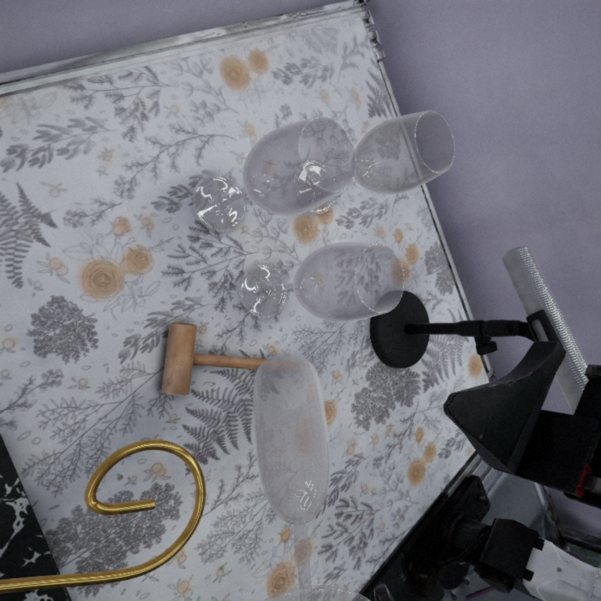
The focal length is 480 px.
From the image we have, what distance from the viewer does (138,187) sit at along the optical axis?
500 mm

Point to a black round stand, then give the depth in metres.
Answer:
(401,332), 0.695 metres

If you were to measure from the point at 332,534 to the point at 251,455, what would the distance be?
0.566 feet

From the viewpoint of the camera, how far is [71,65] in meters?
0.479

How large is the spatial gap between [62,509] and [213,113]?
0.438 meters

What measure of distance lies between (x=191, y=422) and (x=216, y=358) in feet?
0.245

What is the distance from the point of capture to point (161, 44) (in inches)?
21.08

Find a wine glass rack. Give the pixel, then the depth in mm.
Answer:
(18,559), 408 mm

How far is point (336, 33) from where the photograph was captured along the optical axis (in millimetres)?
672

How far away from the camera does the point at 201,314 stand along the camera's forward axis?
53.6 cm

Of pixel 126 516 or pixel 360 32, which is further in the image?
pixel 360 32

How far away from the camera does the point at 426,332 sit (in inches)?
26.27

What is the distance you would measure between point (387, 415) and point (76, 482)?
0.419 metres

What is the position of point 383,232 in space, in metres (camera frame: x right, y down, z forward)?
(0.123, -0.101, 0.712)

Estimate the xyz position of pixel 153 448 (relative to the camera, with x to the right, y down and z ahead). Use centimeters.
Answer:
(-6.4, 6.4, 21.0)

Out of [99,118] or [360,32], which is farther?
[360,32]

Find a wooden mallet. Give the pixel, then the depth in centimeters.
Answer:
(184, 356), 49.3 centimeters

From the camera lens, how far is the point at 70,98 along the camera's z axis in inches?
18.30

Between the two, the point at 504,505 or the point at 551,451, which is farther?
the point at 504,505

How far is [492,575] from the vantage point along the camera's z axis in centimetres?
64.5

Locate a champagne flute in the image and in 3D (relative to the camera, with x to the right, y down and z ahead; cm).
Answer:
(287, 470), at (-0.7, 9.2, 26.0)
